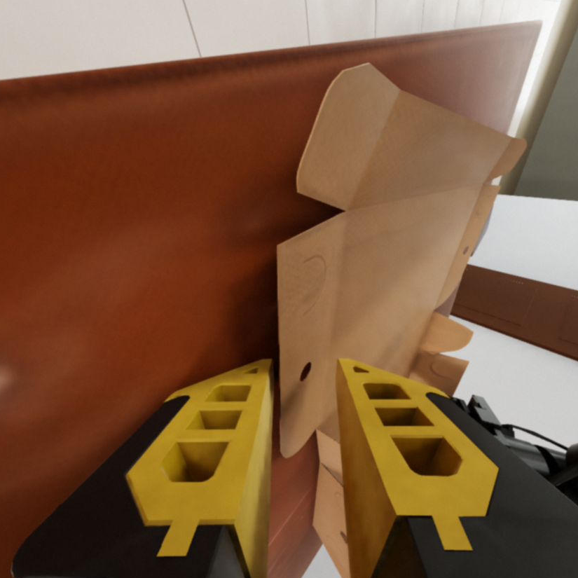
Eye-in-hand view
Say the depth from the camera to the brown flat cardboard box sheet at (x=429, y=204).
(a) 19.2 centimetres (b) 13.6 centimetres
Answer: (b) 13.6 centimetres
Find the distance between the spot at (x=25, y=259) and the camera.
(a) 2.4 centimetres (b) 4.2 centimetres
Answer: (b) 4.2 centimetres
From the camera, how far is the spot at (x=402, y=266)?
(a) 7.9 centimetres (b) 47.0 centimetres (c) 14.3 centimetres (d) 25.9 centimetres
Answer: (c) 14.3 centimetres
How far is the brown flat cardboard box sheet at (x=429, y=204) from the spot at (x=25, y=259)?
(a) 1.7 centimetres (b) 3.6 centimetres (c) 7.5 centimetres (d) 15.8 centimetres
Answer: (d) 15.8 centimetres
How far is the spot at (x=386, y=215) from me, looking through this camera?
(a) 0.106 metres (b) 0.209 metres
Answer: (a) 0.106 metres
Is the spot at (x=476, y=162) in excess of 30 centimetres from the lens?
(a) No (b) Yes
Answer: (a) No
